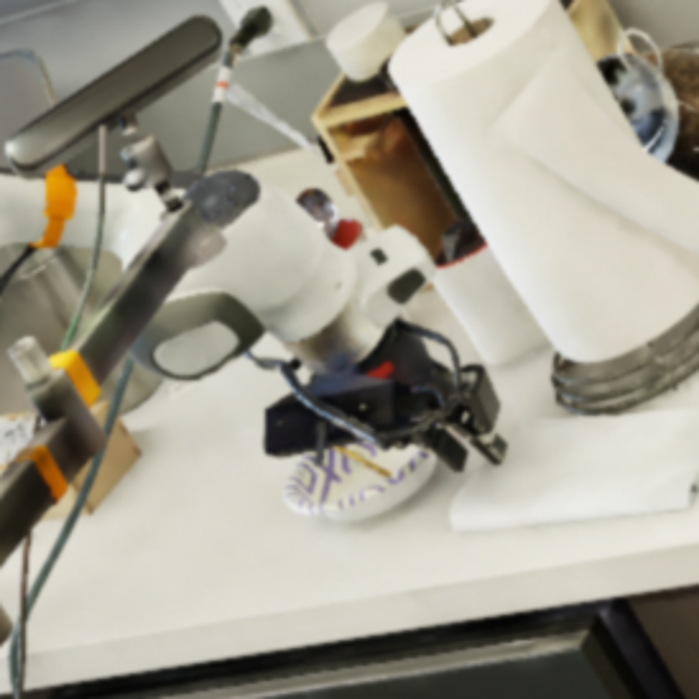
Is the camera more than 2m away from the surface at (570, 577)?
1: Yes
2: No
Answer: 1
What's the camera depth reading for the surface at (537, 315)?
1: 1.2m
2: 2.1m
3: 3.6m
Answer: 3
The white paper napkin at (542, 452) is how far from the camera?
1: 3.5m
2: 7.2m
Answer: 1
